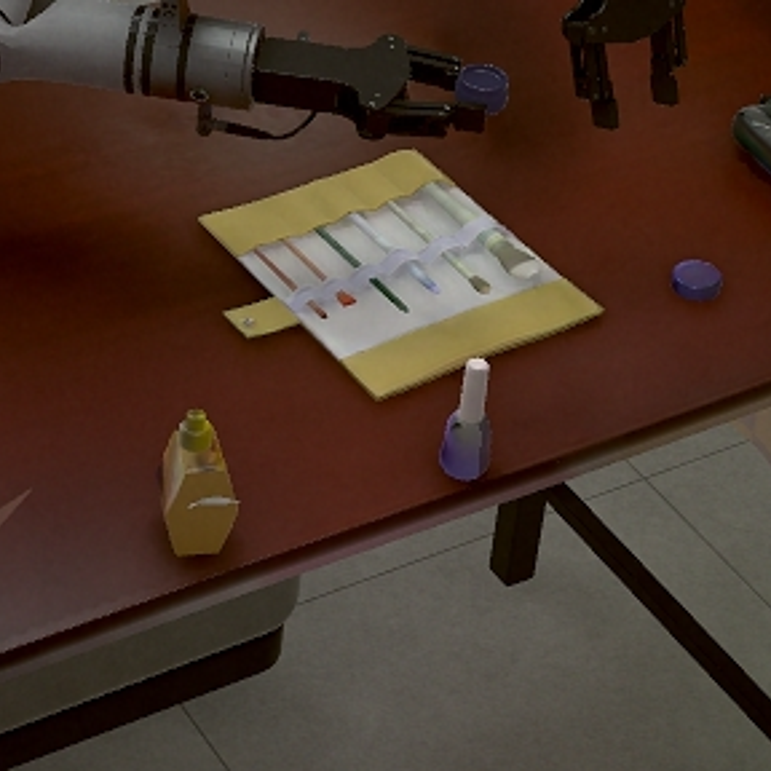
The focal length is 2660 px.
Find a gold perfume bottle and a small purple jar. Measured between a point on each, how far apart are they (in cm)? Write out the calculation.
Gold perfume bottle: pixel (180, 469), depth ~ 159.3 cm
Small purple jar: pixel (472, 89), depth ~ 169.0 cm
Offset across the image ~ 30.0 cm
Depth offset = 169.0 - 159.3 = 9.7 cm
Distance = sqrt(offset across the image**2 + depth offset**2) = sqrt(30.0**2 + 9.7**2) = 31.5 cm
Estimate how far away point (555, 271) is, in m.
1.869
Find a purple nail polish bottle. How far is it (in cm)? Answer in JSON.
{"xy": [459, 448], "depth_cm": 168.0}
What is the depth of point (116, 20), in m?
1.710
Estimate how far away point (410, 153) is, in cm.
195.9
